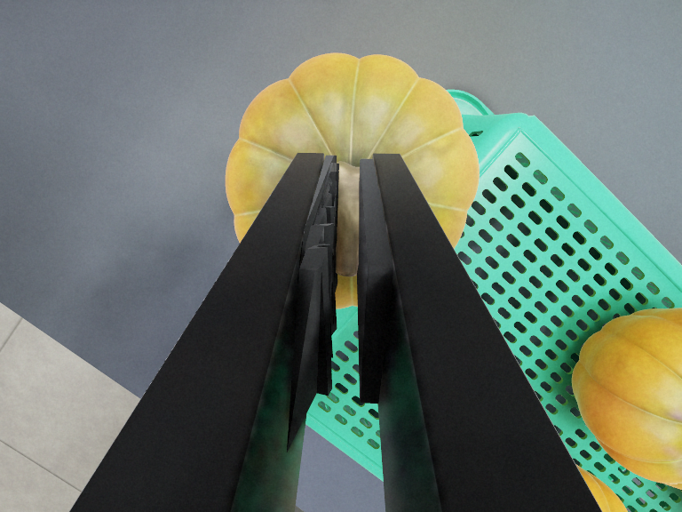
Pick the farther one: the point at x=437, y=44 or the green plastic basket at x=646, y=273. The point at x=437, y=44
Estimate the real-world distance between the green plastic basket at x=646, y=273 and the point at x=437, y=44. Approximately 19.6 cm
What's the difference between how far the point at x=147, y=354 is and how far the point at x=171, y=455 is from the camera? Approximately 26.3 cm
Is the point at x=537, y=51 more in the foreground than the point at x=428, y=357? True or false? False
